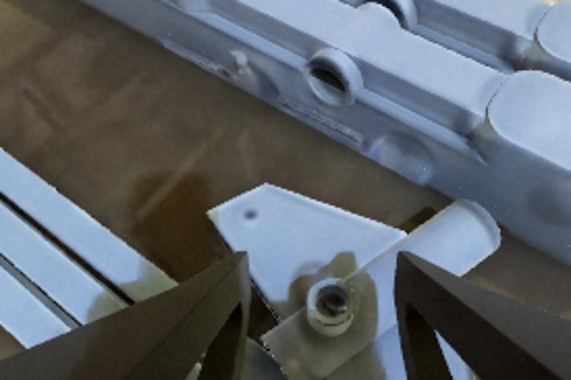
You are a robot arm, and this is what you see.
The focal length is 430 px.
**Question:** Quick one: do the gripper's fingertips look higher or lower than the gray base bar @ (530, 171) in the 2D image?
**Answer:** lower

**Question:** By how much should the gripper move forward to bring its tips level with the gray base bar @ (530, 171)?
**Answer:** approx. 3.7 centimetres

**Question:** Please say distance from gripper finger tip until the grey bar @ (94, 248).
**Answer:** approx. 9.3 centimetres

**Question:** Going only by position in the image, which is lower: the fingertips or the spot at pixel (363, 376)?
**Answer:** the spot at pixel (363, 376)

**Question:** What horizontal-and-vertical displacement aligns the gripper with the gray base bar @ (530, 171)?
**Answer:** right by 7.0 centimetres; up by 1.4 centimetres

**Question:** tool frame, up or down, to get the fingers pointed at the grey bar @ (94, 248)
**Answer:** down

